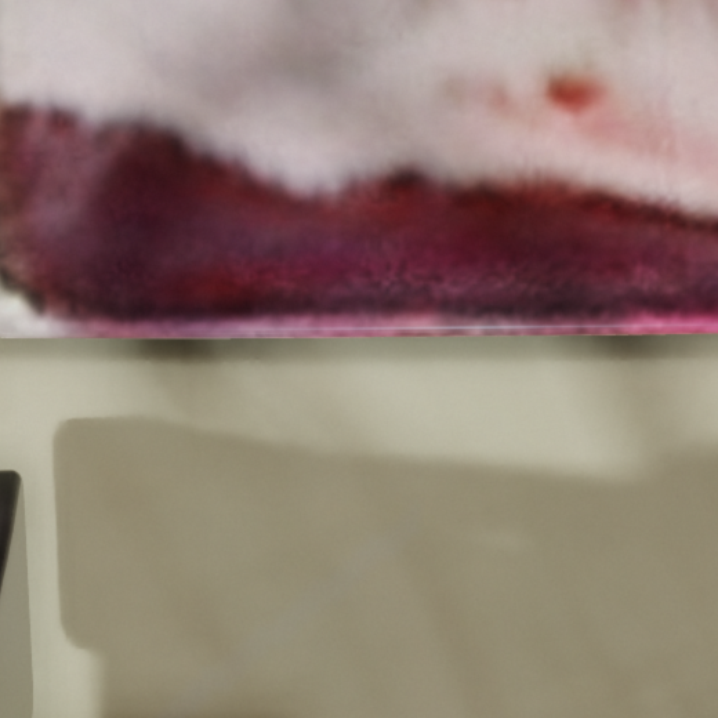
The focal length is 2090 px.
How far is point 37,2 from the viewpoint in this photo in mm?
147

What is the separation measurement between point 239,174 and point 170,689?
0.049 metres

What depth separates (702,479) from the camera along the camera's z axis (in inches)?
6.74

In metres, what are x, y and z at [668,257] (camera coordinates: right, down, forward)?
(0.023, -0.007, 0.155)

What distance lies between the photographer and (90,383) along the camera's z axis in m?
0.166

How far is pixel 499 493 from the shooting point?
171 mm

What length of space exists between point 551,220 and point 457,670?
4.4cm

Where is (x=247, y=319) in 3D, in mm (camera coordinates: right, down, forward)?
(-8, -3, 156)

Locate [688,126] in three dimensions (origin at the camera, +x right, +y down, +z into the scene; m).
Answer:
(0.023, -0.016, 0.152)

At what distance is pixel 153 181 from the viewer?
15.2cm

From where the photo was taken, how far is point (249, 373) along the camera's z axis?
0.166 meters

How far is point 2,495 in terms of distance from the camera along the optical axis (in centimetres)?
14.7

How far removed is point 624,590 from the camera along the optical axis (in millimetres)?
175

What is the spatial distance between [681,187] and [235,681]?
0.187 feet

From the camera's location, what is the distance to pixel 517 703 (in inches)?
7.03
